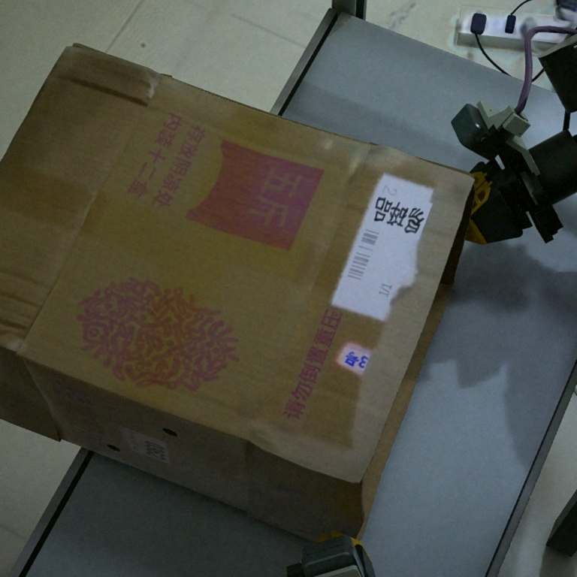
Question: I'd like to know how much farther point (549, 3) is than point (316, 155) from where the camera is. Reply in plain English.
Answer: Point (549, 3) is 50.0in farther back.

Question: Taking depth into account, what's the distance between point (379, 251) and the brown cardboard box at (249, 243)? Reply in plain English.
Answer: roughly 4.3in

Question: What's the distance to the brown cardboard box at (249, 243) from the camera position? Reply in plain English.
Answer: It's roughly 43.1in from the lens.

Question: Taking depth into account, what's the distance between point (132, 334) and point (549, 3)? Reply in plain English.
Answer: Somewhere around 61.9in.

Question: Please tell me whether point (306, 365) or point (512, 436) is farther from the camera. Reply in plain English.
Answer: Point (512, 436) is deeper.

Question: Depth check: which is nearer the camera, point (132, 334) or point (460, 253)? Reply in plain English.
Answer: Pretty sure it's point (132, 334).

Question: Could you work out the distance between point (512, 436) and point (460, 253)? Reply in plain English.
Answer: That's roughly 7.1in.

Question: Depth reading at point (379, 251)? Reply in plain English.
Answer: That's 42.5in.

